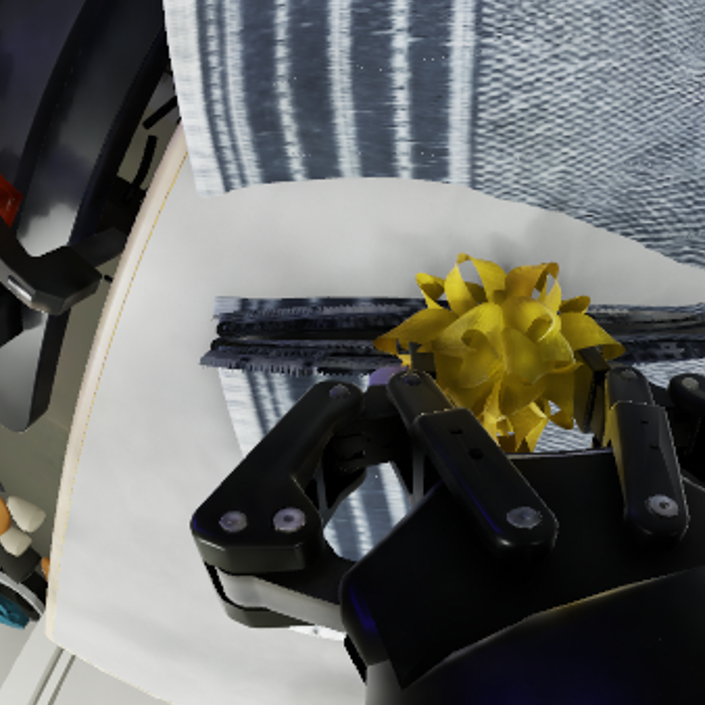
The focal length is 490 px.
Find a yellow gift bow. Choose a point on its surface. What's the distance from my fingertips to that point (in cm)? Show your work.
Where the fingertips would meet: at (493, 346), depth ≈ 17.2 cm
Yellow gift bow: at (520, 338), depth ≈ 13.7 cm
Forward = object depth - fingertip depth = 13.7 - 17.2 = -3.5 cm
Right of the fingertips ≈ 0.2 cm
Down from the fingertips ≈ -0.4 cm
Total distance = sqrt(forward^2 + right^2 + down^2) = sqrt((-3.5)^2 + 0.2^2 + (-0.4)^2) = 3.5 cm
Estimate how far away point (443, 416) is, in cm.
10.0
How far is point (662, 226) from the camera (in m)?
0.173
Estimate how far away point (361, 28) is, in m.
0.134
